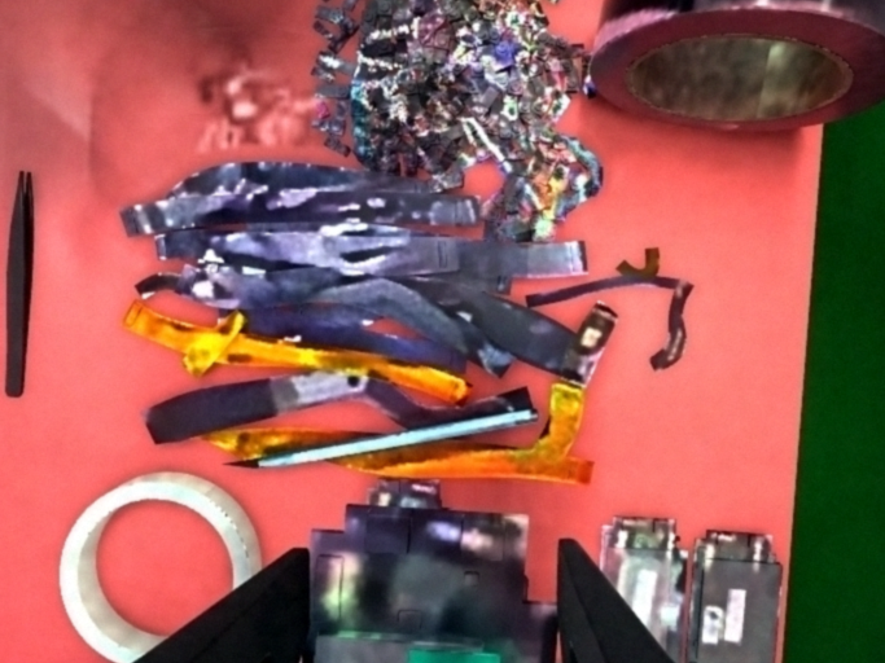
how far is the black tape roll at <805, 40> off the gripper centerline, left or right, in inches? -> right by 4.4
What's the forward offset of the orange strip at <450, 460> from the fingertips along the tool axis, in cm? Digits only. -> 15.1
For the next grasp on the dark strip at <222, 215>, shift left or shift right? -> left
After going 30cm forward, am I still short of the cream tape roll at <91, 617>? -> no
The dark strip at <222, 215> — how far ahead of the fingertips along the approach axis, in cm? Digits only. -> 17.4
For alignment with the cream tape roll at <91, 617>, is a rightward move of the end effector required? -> no
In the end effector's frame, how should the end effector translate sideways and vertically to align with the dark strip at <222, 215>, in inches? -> left by 5.3, up by 1.9
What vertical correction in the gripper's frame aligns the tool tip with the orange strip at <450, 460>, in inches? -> down by 3.2
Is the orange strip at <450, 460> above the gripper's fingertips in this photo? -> yes
